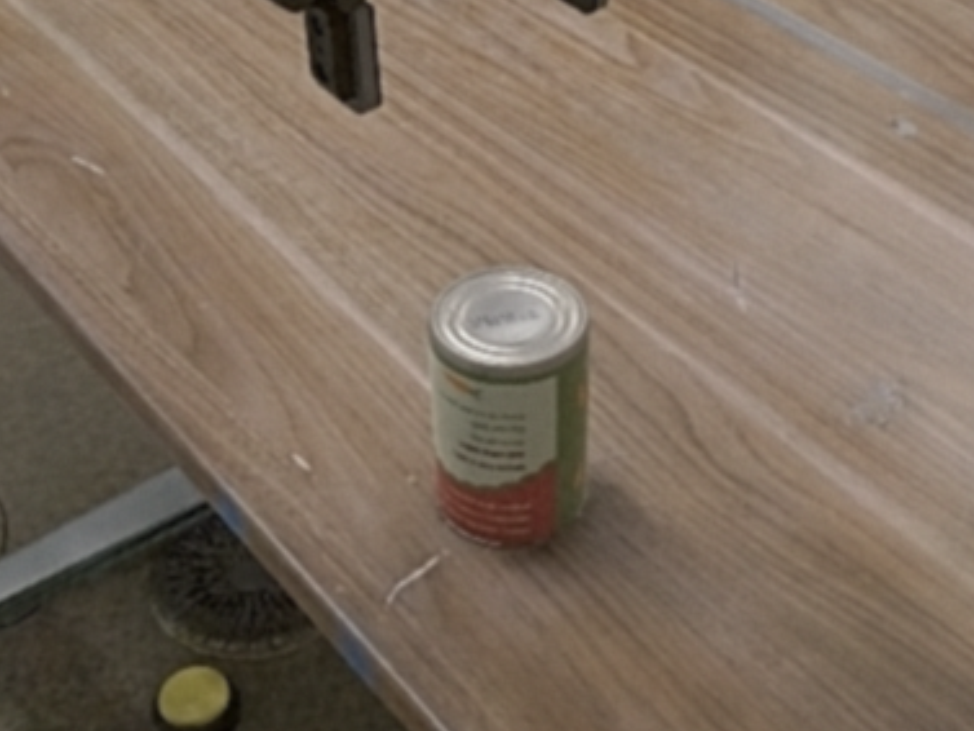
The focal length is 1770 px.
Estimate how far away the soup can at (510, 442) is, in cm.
74.4
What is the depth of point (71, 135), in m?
0.99
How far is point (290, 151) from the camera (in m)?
0.97
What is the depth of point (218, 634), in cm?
182.1
